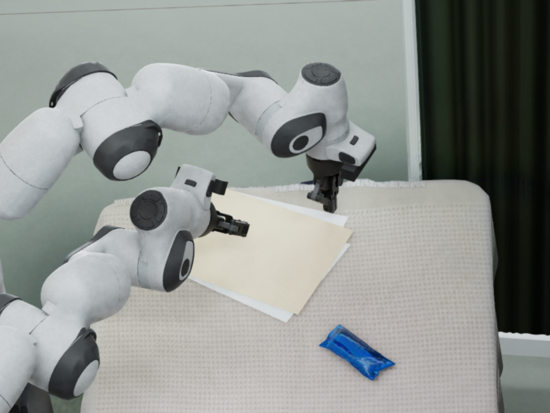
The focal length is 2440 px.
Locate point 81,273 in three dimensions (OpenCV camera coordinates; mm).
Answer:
(-310, 108, 3917)

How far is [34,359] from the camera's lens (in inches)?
149.90

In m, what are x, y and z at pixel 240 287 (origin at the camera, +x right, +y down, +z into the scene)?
(-0.063, 0.147, 4.419)

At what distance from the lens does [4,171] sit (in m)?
3.954

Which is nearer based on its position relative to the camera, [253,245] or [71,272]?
[71,272]

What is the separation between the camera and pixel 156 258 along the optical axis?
4.185 m

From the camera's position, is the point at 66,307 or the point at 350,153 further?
the point at 350,153

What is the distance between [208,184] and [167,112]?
1.082 feet

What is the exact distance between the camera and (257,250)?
4477 millimetres

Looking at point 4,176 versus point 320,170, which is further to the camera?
point 320,170

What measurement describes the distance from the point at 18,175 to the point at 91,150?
0.125m

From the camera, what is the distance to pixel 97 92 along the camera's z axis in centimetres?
397.6

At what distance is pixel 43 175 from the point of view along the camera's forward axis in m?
3.950

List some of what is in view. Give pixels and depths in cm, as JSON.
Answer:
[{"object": "white paper sheets", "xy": [274, 310], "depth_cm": 438.0}, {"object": "blue snack packet", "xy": [358, 358], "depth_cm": 426.8}]

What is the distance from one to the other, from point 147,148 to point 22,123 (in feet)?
0.680

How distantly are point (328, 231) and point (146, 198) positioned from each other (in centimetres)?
45.6

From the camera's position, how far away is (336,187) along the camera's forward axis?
14.641ft

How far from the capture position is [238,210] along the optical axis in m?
4.548
